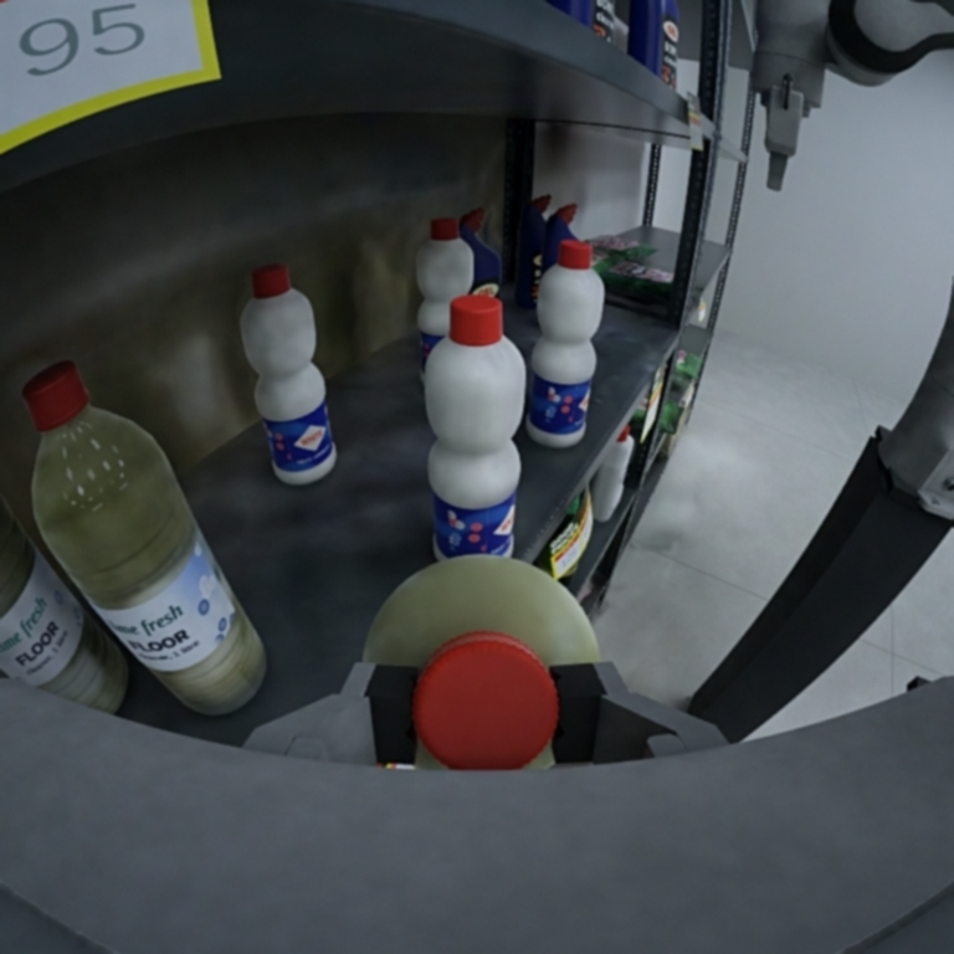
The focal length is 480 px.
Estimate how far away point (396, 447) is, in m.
0.512
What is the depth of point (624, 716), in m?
0.080
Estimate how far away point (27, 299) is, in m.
0.263
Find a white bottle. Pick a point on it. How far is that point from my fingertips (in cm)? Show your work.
Where the fingertips would meet: at (484, 689), depth ≈ 10.5 cm
White bottle: at (467, 436), depth ≈ 28.6 cm
Forward = object depth − fingertip depth = 28.6 − 10.5 = 18.1 cm
Right of the fingertips ≈ -0.7 cm
Down from the fingertips ≈ -7.4 cm
Straight-line distance = √(forward² + right² + down²) = √(18.1² + (-0.7)² + (-7.4)²) = 19.6 cm
